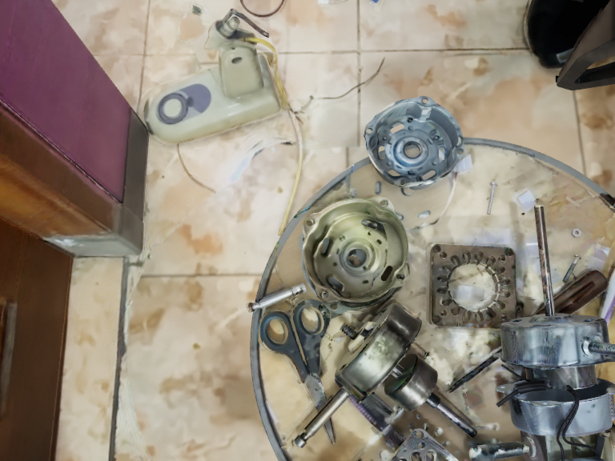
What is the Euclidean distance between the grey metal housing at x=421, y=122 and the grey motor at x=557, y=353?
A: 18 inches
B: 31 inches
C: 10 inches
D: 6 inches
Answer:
C
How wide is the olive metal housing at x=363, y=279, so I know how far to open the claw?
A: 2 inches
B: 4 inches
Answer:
B
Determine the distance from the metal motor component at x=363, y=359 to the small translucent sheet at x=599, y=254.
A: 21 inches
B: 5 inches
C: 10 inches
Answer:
C
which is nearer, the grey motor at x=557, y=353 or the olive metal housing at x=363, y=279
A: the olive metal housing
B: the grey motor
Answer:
B
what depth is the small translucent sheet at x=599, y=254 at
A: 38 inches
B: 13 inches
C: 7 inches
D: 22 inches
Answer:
D
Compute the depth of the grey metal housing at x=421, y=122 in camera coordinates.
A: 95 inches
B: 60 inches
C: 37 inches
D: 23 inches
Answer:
D
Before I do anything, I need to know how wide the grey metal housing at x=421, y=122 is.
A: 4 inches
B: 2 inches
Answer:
A
